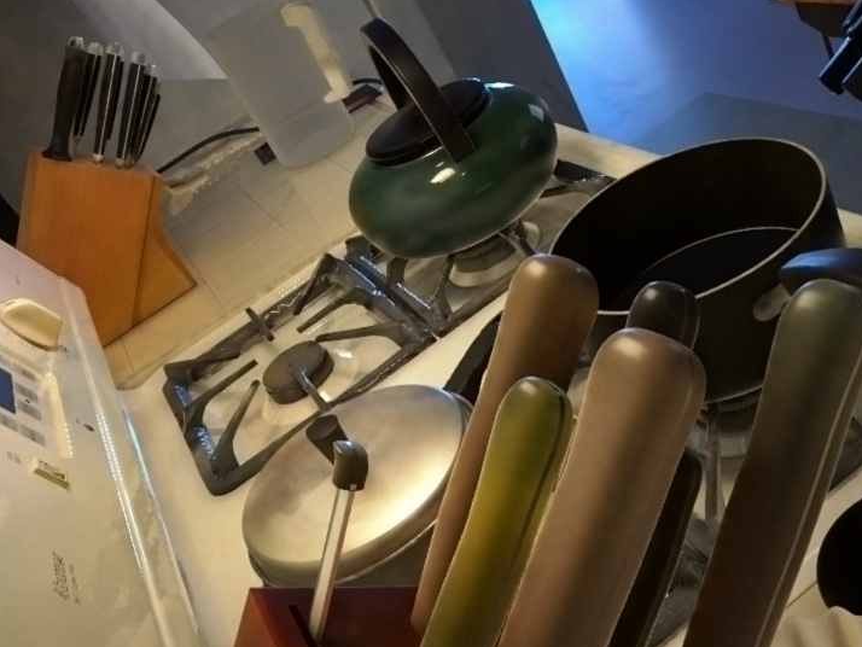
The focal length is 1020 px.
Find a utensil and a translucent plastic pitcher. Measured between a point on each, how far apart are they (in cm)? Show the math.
Utensil: at (349, 454), depth ≈ 29.2 cm
Translucent plastic pitcher: at (269, 53), depth ≈ 133.1 cm
Difference across the image ≈ 46.4 cm
Depth difference = 133.1 - 29.2 = 103.9 cm
Distance = sqrt(difference across the image^2 + depth difference^2) = sqrt(46.4^2 + 103.9^2) = 113.8 cm
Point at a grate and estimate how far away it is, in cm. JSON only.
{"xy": [210, 459], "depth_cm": 84.7}
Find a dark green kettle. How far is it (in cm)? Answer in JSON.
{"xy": [438, 200], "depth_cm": 89.9}
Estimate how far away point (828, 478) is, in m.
0.269
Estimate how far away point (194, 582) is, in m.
0.758
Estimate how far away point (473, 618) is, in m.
0.223
